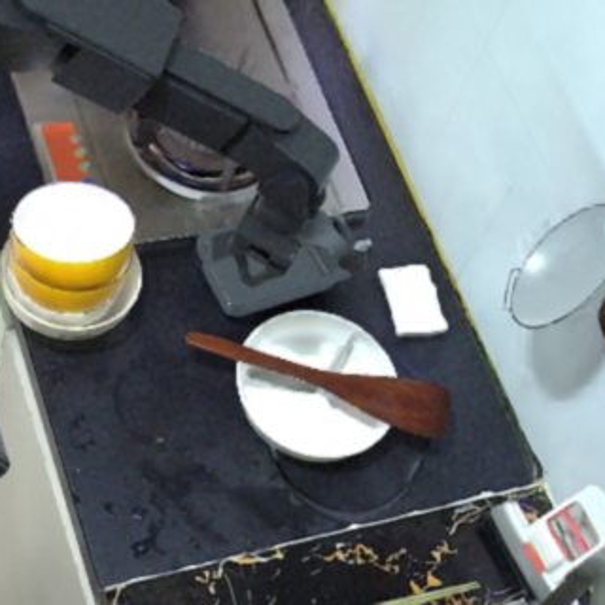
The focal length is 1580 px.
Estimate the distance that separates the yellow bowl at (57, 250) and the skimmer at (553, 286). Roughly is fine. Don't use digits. Fifty-five centimetres
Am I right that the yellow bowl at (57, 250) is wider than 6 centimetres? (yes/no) Yes
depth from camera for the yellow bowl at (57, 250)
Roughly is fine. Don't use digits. One hundred seventy-eight centimetres
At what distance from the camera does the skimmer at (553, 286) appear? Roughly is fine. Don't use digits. One hundred seventy-two centimetres
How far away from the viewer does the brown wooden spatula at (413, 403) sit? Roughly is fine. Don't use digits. One hundred eighty-four centimetres
